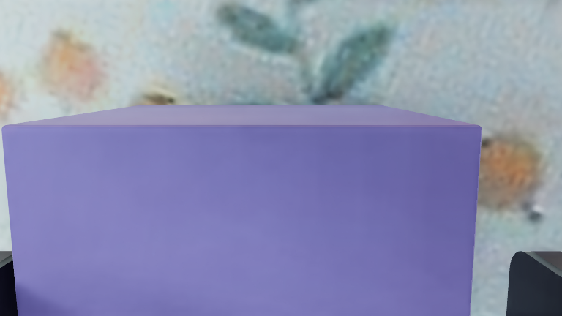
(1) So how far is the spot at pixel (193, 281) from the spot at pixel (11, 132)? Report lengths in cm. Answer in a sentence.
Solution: The estimated distance from the spot at pixel (11, 132) to the spot at pixel (193, 281) is 3.5 centimeters.
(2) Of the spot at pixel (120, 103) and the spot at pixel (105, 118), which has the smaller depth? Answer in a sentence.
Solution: In the comparison between the spot at pixel (120, 103) and the spot at pixel (105, 118), the closer to the camera is the spot at pixel (105, 118).
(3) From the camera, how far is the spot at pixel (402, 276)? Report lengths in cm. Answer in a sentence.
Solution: The spot at pixel (402, 276) appears at a camera distance of 7.4 centimeters.
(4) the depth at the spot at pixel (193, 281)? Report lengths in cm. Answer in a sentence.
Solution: By my estimate, the spot at pixel (193, 281) is 7.4 centimeters from the camera.
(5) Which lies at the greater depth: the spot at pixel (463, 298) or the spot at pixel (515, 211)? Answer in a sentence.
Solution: Between the spot at pixel (463, 298) and the spot at pixel (515, 211), the object deeper in the scene is the spot at pixel (515, 211).
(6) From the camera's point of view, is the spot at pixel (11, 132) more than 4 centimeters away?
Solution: Yes.
